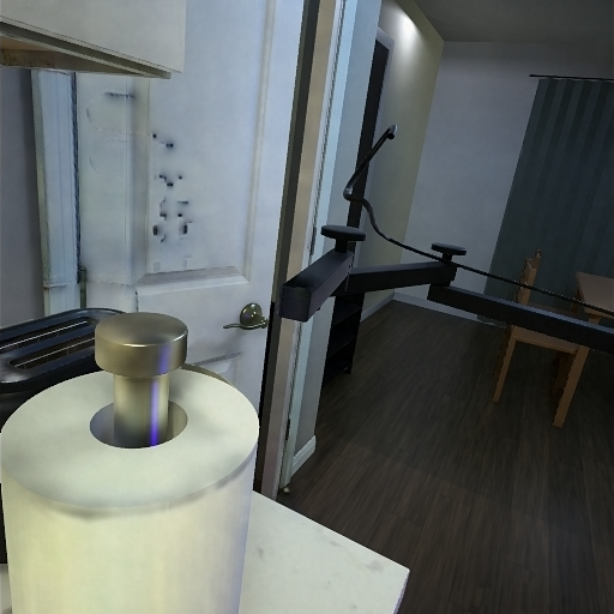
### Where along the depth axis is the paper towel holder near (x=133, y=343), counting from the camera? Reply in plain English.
About 17.0 centimetres from the camera.

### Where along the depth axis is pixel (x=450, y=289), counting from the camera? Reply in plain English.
About 55.6 centimetres from the camera.

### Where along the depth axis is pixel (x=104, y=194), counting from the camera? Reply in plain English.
About 78.9 centimetres from the camera.

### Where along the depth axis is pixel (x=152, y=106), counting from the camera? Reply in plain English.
About 80.0 centimetres from the camera.

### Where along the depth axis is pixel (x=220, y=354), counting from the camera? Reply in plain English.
About 108.3 centimetres from the camera.

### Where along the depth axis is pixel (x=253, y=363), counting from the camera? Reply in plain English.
About 117.2 centimetres from the camera.

